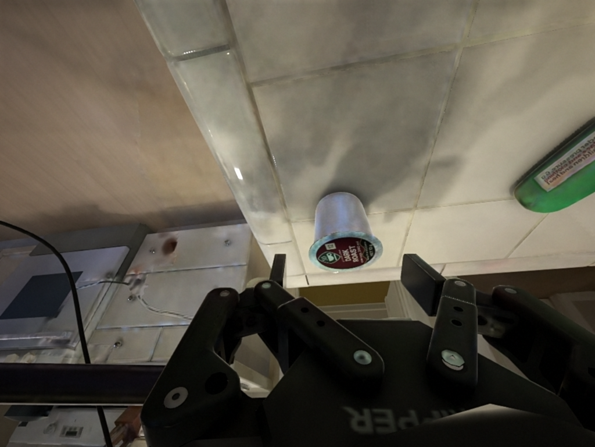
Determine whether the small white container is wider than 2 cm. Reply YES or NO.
YES

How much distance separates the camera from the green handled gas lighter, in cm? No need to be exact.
roughly 15 cm

